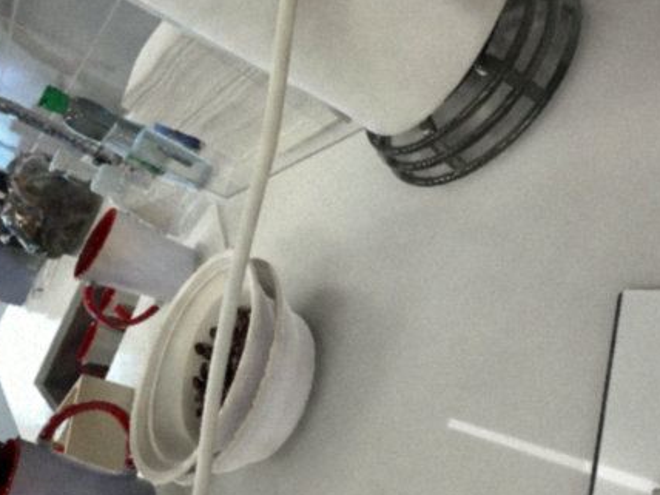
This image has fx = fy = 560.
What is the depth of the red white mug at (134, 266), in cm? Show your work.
Real span ≈ 11.7 cm
Opposite edges: (105, 325), (154, 229)
Span in the image = √((154 − 105)² + (325 − 229)²) = 108 px
Depth = focal length × real span ÷ span in the image = 560 × 11.7 ÷ 108 = 60.7 cm
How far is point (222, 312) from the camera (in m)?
0.27
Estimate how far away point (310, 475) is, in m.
0.34
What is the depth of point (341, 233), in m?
0.43
